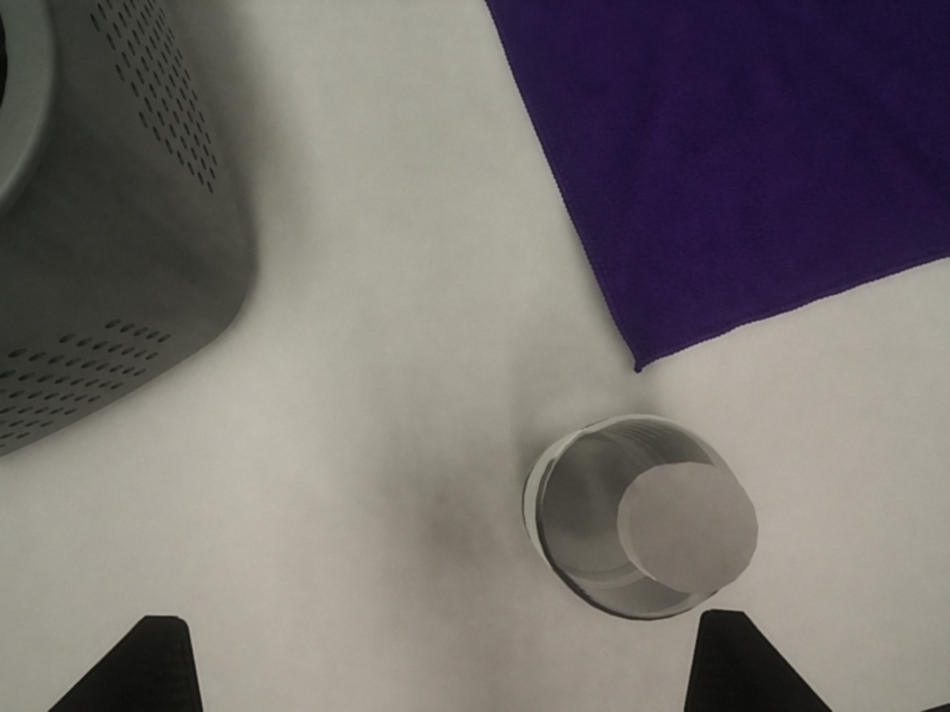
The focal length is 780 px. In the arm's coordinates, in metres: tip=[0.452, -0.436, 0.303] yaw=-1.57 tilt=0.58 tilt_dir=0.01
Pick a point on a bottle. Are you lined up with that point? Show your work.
Bottle: at (683, 514)
Spot straight below the gripper: (465, 538)
Offset right in the picture ≈ 0.053 m
Offset up in the picture ≈ 0.017 m
Picture right, in the arm's axes = (cos(yaw), sin(yaw)) = (cos(-1.57), sin(-1.57)) = (0.001, -1.000)
Picture up, in the arm's axes = (-sin(yaw), cos(yaw)) = (1.000, 0.001)
Move = offset right * picture right + offset up * picture up = 0.053 * (0.001, -1.000) + 0.017 * (1.000, 0.001) = (0.017, -0.053) m
Goal = tip + move = (0.452, -0.436) + (0.017, -0.053) = (0.469, -0.489) m
Distance to move = sqrt(0.017^2 + (-0.053)^2) = 0.056 m
Lined up (within 0.02 m)? 0.056 >= 0.02, so no
